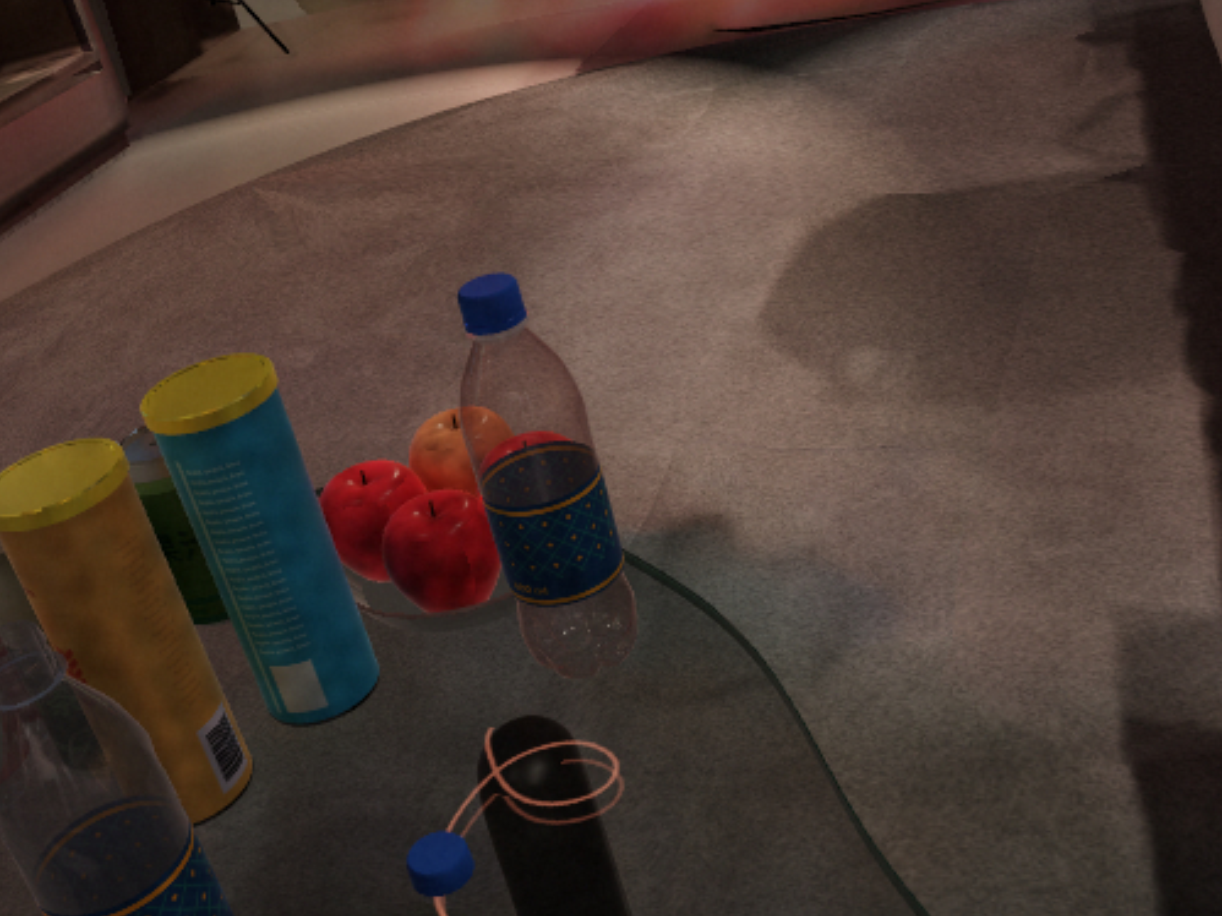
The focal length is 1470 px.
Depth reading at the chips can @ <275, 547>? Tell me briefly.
It's roughly 30.2 inches from the lens.

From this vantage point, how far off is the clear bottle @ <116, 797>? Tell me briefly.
It's roughly 21.1 inches from the lens.

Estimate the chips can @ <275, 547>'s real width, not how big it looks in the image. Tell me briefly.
I'd estimate 2.6 inches.

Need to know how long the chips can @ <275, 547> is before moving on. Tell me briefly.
Probably 8.3 inches.

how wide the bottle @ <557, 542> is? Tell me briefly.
2.4 inches wide.

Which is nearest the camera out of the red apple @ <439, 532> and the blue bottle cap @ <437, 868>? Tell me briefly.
The blue bottle cap is closest.

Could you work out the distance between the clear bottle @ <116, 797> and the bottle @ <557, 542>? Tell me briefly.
Straight line: 10.9 inches.

